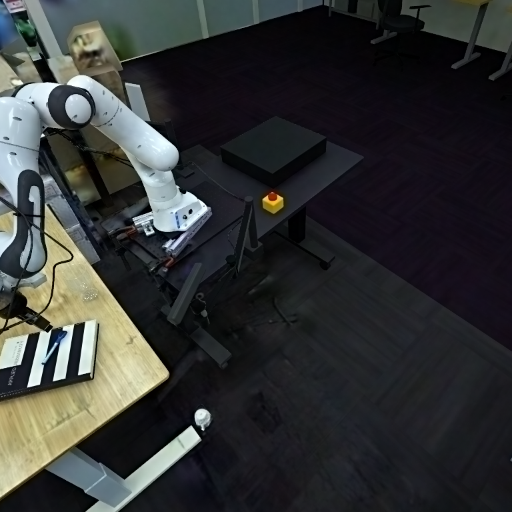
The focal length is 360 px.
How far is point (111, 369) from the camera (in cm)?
116.1
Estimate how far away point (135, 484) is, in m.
1.54
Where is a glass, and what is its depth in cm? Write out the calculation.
Pixel: (79, 281)
Opposite edges: (71, 264), (89, 300)
Size in the image = sqrt((89 - 71)**2 + (300 - 264)**2) = 40 px
True size ~ 14.7 cm
Distance = focal length * true size / size in the image = 360 * 14.7 / 40 = 132.3 cm
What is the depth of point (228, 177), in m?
1.80
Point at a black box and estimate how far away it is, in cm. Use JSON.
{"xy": [274, 144], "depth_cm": 183.8}
